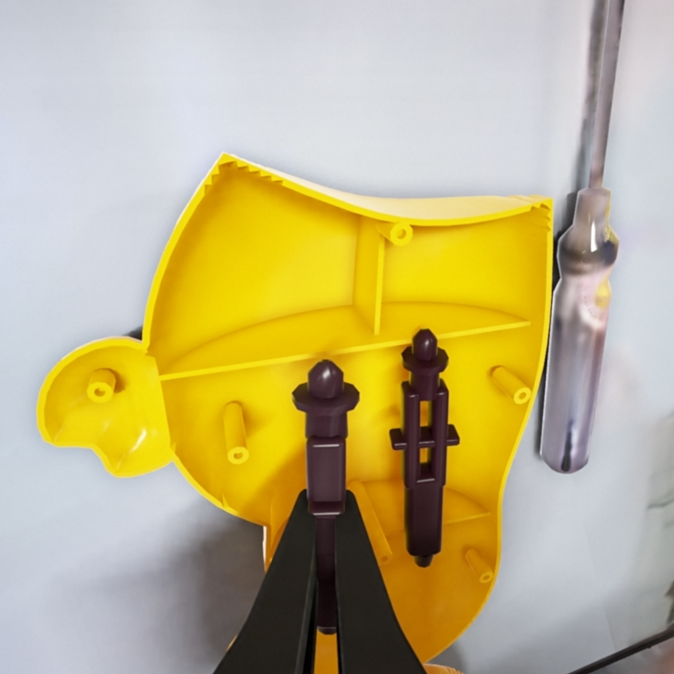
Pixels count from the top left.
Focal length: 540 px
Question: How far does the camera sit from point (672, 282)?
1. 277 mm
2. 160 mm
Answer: 2.

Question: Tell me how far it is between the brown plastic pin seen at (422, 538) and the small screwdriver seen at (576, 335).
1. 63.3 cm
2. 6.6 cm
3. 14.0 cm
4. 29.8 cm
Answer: 2.

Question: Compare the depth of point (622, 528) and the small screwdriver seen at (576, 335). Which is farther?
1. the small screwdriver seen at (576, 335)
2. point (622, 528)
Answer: 2.

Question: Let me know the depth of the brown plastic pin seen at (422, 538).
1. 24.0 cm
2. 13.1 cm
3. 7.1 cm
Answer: 2.

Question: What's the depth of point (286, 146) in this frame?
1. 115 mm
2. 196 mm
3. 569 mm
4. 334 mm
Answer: 1.

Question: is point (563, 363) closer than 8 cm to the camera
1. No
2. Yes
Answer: 1.

